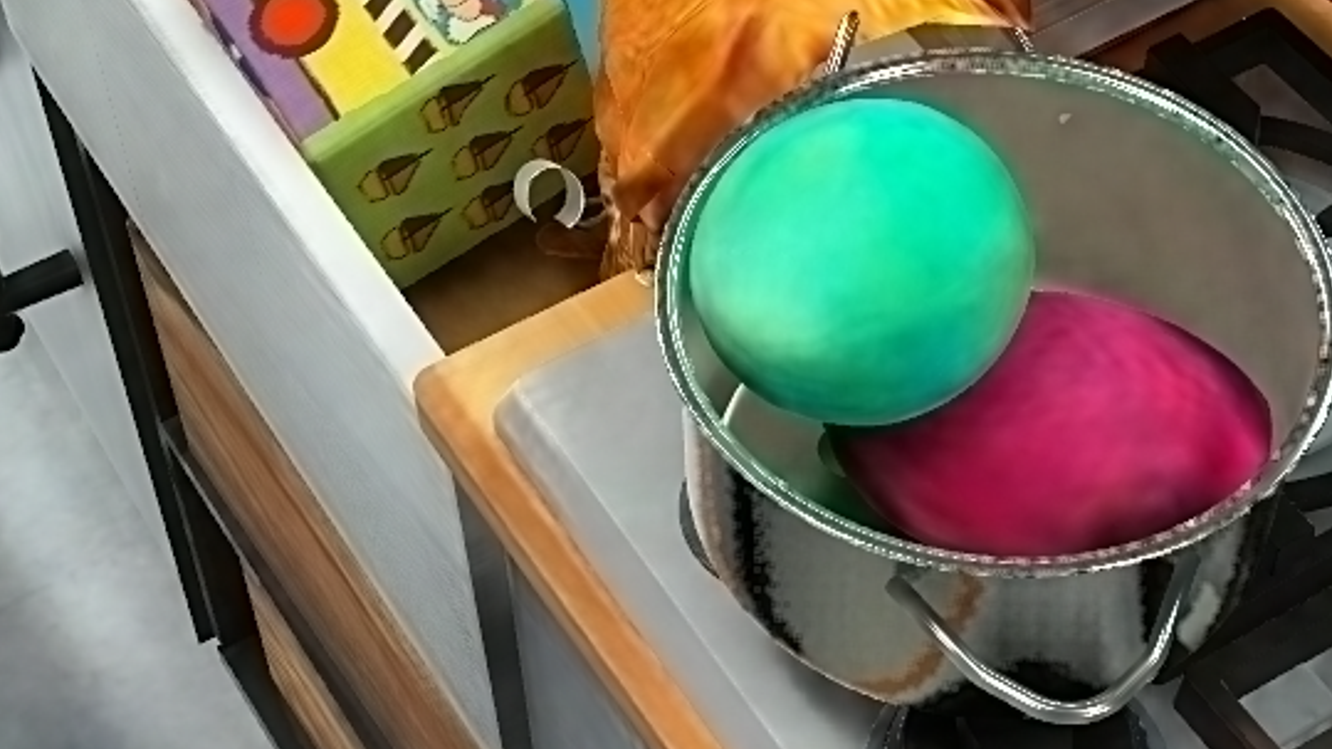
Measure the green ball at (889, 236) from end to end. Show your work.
Real span ≈ 6.3 cm
Edges: (743, 383), (983, 143)
Apparent span = √((983 − 743)² + (383 − 143)²) = 339 px
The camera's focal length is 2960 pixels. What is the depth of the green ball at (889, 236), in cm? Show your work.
Depth = focal length × real span / apparent span = 2960 × 6.3 / 339 = 55.0 cm
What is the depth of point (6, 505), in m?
1.373
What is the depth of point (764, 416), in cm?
61.0
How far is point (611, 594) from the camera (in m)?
0.627
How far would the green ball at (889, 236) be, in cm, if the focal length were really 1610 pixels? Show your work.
Depth = focal length × real span / apparent span = 1610 × 6.3 / 339 = 29.9 cm
